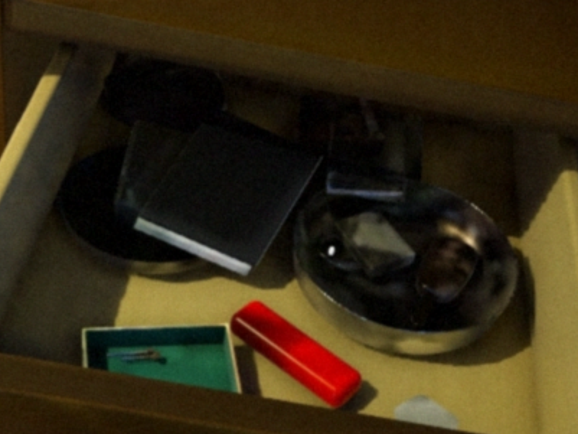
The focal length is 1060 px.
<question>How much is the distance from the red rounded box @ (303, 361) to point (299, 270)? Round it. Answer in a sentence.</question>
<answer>The 3D distance between the red rounded box @ (303, 361) and point (299, 270) comes to 6cm.</answer>
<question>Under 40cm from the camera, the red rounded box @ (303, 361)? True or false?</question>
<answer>False</answer>
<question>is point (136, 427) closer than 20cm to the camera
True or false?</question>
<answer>False</answer>
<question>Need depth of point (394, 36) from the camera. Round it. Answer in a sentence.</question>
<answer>The camera's distance to point (394, 36) comes out to 56cm.</answer>
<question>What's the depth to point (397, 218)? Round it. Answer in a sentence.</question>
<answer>Point (397, 218) appears at a camera distance of 64cm.</answer>
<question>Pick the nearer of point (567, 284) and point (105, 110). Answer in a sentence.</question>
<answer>Comparing point (567, 284) and point (105, 110), the smaller distance from the camera belongs to point (567, 284).</answer>
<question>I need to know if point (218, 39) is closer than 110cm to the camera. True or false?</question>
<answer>True</answer>
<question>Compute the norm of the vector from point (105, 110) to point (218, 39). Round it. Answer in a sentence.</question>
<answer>The distance from point (105, 110) to point (218, 39) is 17cm.</answer>
